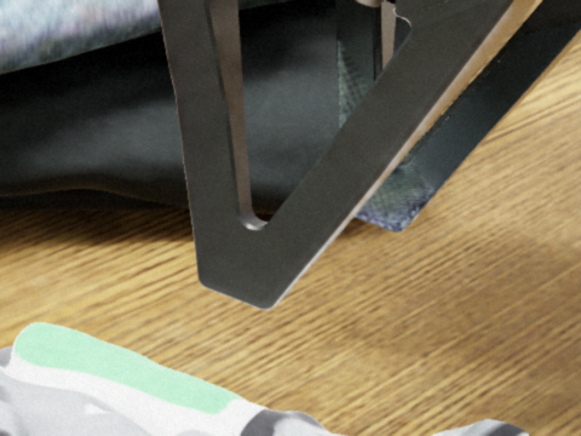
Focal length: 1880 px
The spot at pixel (x=108, y=74): less than 20 centimeters from camera? Yes or no? Answer: No.
Estimate the distance that separates the spot at pixel (x=108, y=74) and the spot at pixel (x=90, y=49). Answer: Approximately 2.3 centimeters.
Tell me how far into the scene the spot at pixel (x=90, y=49) sits, measured from the camera. Answer: Approximately 46.8 centimeters.
what depth is the spot at pixel (x=498, y=15) at Answer: Approximately 28.3 centimeters.
Of the spot at pixel (x=423, y=69) and the spot at pixel (x=493, y=282), which sits deeper in the scene? Answer: The spot at pixel (x=493, y=282).
How far is the spot at pixel (x=16, y=121) from me, looking through this camera? Answer: Approximately 47.5 centimeters.
what is distance of the spot at pixel (x=72, y=109) to the camera Answer: Approximately 47.9 centimeters.
